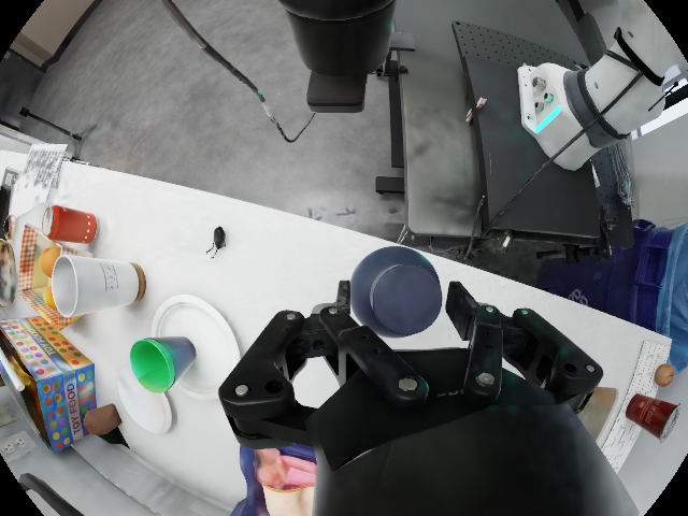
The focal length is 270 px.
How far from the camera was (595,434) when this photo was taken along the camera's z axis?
1.187 feet

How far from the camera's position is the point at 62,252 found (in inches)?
11.95

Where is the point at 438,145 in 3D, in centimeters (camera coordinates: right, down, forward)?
(15.8, -18.9, 41.3)

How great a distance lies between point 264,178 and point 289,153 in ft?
0.591

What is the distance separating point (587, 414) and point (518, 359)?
72.3 centimetres

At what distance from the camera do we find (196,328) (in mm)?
380

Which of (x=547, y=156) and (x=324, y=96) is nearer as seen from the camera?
(x=324, y=96)

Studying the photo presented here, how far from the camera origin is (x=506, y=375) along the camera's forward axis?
3.06 inches

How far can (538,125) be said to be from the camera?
340mm

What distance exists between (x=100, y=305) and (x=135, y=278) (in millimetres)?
86

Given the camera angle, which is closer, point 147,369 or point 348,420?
point 348,420

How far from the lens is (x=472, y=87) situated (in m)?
0.362

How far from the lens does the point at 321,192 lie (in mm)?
1271

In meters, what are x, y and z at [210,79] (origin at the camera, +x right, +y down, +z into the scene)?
(-0.854, -1.142, 1.330)

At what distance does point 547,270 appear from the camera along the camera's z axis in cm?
114.1

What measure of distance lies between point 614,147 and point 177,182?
6.073 ft

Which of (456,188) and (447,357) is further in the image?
(456,188)

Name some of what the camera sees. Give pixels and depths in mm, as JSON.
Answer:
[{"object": "red can", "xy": [63, 220], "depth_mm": 302}, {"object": "printed sheets", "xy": [49, 165], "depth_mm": 414}, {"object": "white cup", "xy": [113, 278], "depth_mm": 304}, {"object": "papers", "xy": [42, 197], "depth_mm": 413}, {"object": "green cup", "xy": [159, 373], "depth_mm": 325}]
